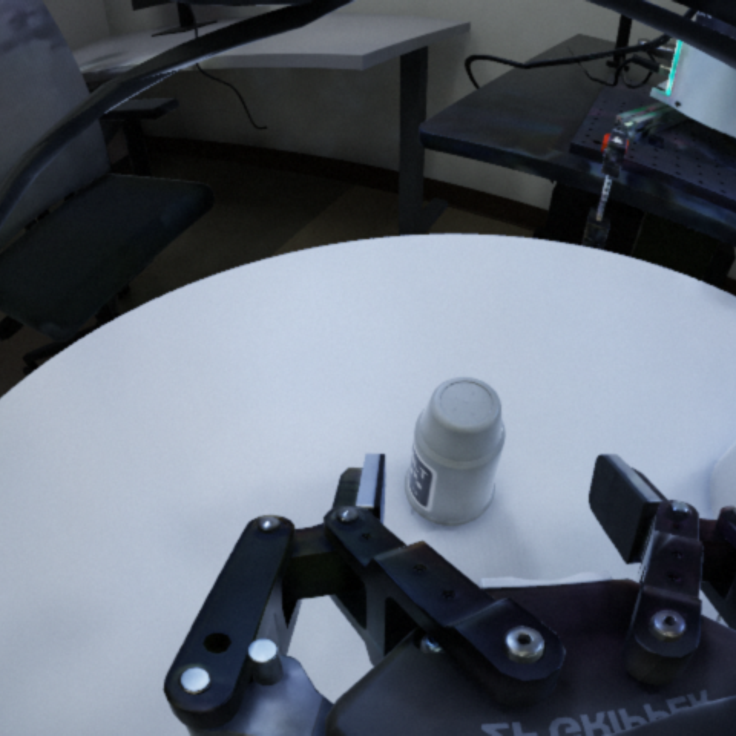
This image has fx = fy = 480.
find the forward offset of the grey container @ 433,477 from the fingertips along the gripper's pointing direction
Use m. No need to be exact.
0.03 m
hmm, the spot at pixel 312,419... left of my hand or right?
left
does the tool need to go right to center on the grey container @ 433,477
no
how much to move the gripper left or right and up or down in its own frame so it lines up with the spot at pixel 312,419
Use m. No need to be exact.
left: 0.08 m; down: 0.02 m
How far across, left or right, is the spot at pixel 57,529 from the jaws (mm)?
left: 221 mm
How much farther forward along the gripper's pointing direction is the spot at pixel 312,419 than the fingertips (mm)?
98 mm
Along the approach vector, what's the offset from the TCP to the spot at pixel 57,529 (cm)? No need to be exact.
3 cm
